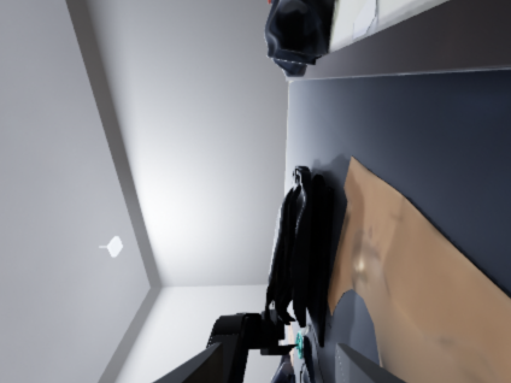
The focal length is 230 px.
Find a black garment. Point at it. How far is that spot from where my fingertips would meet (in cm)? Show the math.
Where the fingertips would meet: pixel (279, 361), depth ≈ 8.2 cm
Black garment: pixel (307, 37), depth ≈ 43.6 cm
Forward = object depth - fingertip depth = 43.6 - 8.2 = 35.4 cm
Right of the fingertips ≈ 5.3 cm
Down from the fingertips ≈ -35.3 cm
Total distance = √(forward² + right² + down²) = √(35.4² + 5.3² + (-35.3)²) = 50.3 cm
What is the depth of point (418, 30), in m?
0.160
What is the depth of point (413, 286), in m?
0.179
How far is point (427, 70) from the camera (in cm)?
15.2
